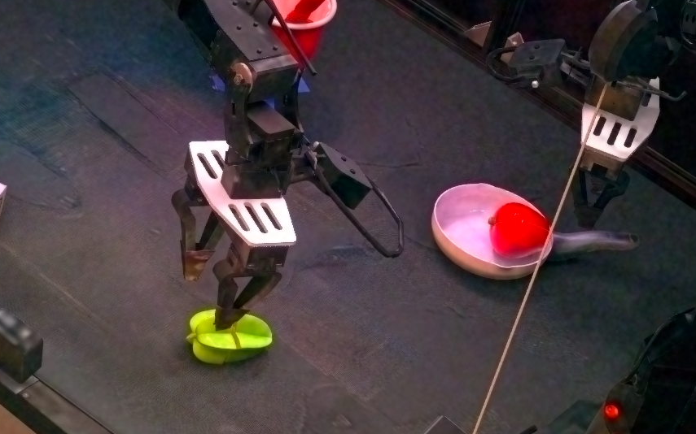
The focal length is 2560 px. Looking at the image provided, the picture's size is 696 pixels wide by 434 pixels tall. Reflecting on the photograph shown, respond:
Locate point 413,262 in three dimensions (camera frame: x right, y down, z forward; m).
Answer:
(0.061, 0.042, 2.382)

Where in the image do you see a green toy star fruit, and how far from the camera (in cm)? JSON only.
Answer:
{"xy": [201, 326], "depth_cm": 218.2}

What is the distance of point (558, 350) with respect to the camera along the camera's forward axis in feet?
7.663

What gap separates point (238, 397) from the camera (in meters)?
2.179

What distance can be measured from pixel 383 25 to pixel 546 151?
0.767ft

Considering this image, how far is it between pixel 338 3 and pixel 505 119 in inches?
8.99

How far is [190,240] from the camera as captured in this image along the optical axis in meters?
2.185

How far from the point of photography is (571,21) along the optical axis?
8.511 ft

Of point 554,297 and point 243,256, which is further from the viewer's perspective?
point 554,297

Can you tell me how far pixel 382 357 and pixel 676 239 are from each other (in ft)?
1.297

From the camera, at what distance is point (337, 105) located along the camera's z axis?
254.4 centimetres

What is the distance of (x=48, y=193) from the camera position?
91.58 inches

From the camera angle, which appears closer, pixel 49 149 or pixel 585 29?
pixel 49 149

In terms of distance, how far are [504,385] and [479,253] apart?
6.96 inches

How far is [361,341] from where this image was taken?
2.276 meters

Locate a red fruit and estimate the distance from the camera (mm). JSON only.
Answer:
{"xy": [504, 214], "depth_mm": 2392}

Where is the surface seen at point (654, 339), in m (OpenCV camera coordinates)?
(0.246, 0.099, 2.066)

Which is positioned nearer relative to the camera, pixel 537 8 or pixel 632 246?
pixel 632 246

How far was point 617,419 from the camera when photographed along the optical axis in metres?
2.112
